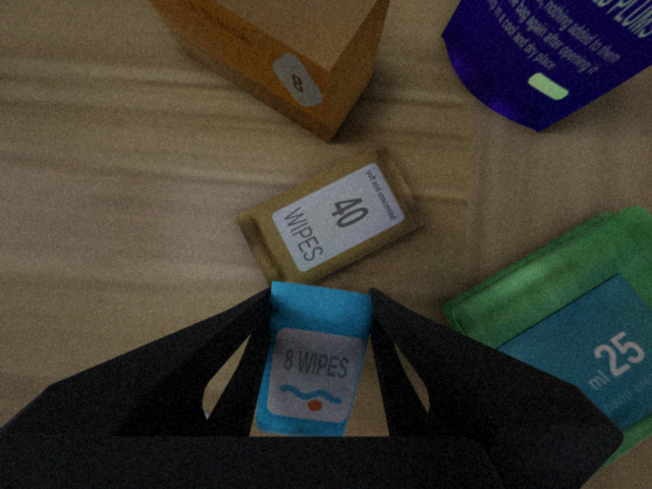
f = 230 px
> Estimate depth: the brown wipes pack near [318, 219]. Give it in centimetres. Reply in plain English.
It's about 16.4 cm away.
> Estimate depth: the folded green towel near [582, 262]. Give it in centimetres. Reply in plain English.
It's about 16.2 cm away.
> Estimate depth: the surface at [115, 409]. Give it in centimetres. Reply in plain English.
It's about 3.4 cm away.
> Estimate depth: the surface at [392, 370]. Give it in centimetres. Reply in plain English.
It's about 8.6 cm away.
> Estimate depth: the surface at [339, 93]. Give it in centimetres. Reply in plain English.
It's about 15.2 cm away.
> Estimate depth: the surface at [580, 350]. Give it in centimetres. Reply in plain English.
It's about 15.5 cm away.
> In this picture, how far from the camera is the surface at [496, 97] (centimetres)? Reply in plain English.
Its depth is about 19.0 cm.
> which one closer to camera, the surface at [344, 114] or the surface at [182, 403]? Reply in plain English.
The nearer one is the surface at [182, 403].
